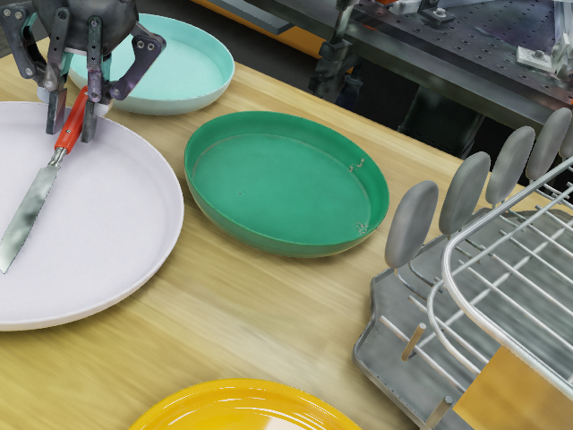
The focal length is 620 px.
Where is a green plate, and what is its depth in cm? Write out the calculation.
Position in the image: (295, 168)
Edges: (184, 151), (384, 217)
Size in pixels = sqrt((384 - 184)**2 + (217 - 151)**2) = 211 px
True size ~ 18.3 cm
Depth = focal length * true size / size in pixels = 620 * 18.3 / 211 = 53.8 cm
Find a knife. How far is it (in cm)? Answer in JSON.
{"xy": [40, 188], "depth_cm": 48.3}
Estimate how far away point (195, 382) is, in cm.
39.4
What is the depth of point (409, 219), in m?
0.357
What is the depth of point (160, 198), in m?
0.516
